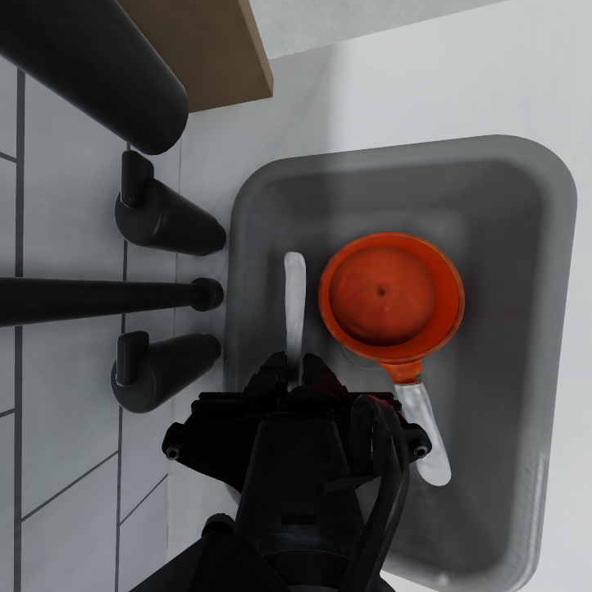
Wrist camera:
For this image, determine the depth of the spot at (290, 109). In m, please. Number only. 0.117
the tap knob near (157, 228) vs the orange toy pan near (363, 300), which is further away orange toy pan
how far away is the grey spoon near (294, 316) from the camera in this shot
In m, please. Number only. 0.126
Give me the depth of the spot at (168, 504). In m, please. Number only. 0.153
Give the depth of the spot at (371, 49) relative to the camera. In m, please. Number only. 0.104
